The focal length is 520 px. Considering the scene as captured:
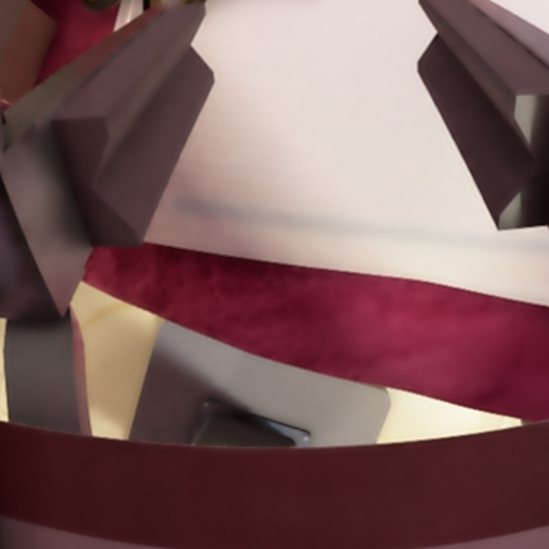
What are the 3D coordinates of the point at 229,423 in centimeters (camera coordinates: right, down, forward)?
(-7.8, 25.7, 86.3)

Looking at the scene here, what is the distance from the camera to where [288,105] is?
0.175 m

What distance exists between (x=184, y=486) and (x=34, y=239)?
42 mm

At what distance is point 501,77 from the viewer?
0.054 m

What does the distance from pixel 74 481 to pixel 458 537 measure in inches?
0.64

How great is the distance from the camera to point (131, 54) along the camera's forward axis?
7.4 cm

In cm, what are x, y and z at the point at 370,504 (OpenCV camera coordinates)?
(0.4, 1.0, 2.0)

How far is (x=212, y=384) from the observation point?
89.6 cm

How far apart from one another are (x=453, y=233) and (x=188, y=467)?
0.170 metres

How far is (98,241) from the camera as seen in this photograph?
68 millimetres

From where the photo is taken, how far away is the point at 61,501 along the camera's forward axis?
2.1 centimetres

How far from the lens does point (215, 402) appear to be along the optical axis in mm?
889

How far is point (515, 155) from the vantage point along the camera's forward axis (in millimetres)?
62

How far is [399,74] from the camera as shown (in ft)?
0.557

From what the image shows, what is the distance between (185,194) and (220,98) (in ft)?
0.121

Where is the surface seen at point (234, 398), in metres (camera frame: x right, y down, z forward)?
(-0.071, 0.220, 0.895)
